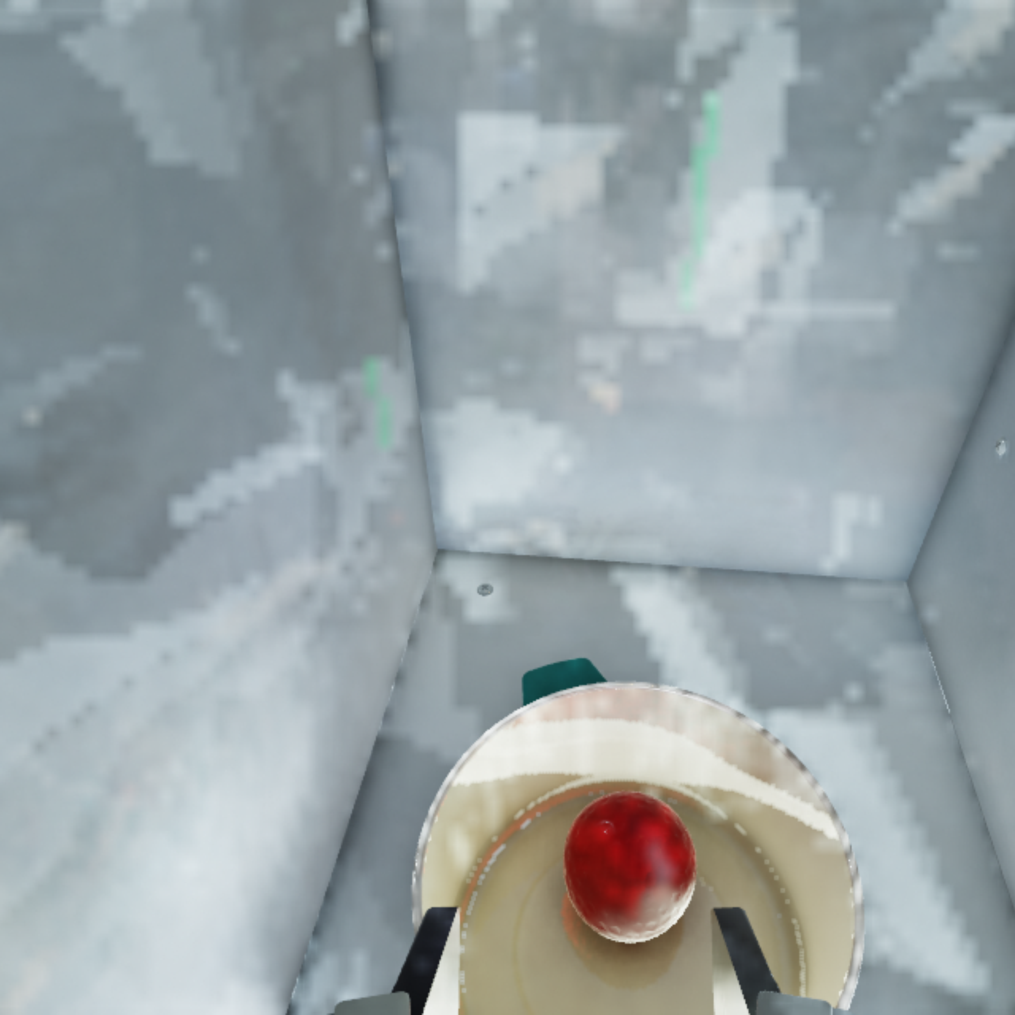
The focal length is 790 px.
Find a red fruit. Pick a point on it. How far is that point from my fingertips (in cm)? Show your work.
Where the fingertips would meet: pixel (585, 949), depth ≈ 15.2 cm
Red fruit: pixel (643, 890), depth ≈ 23.6 cm
Ahead = object depth - fingertip depth = 23.6 - 15.2 = 8.4 cm
Right of the fingertips ≈ 1.7 cm
Down from the fingertips ≈ 2.9 cm
Straight-line distance = sqrt(ahead^2 + right^2 + down^2) = sqrt(8.4^2 + 1.7^2 + 2.9^2) = 9.0 cm
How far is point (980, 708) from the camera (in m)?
0.308
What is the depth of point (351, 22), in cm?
24.0
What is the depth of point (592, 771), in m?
0.296
